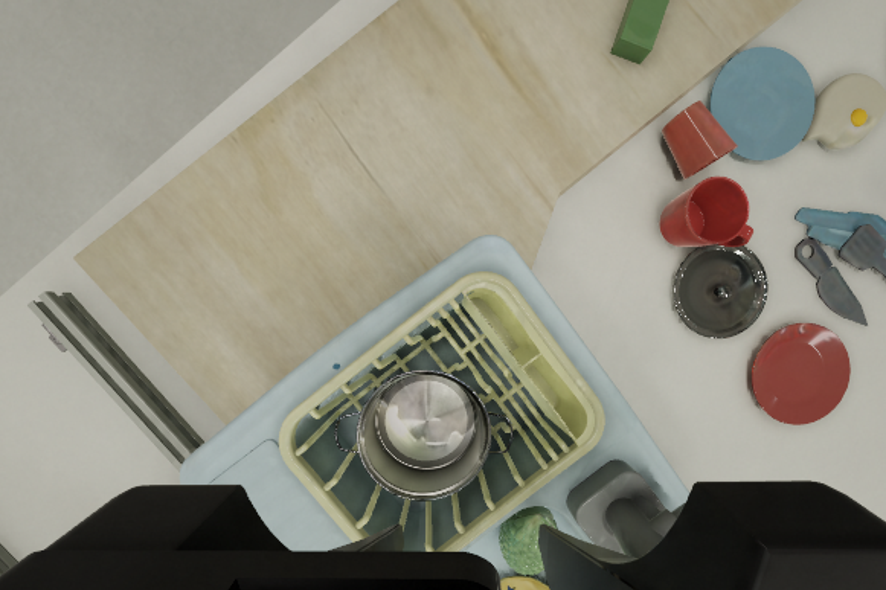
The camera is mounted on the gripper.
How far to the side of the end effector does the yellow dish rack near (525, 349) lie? Right 4.1 centimetres.
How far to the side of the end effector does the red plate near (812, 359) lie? Right 35.5 centimetres.
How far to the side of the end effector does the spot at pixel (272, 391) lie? Left 12.9 centimetres.
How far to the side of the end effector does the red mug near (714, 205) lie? Right 23.1 centimetres.
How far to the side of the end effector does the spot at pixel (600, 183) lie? Right 12.7 centimetres.
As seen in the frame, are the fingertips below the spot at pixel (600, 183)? Yes.
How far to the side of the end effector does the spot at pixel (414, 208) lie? Left 5.1 centimetres.
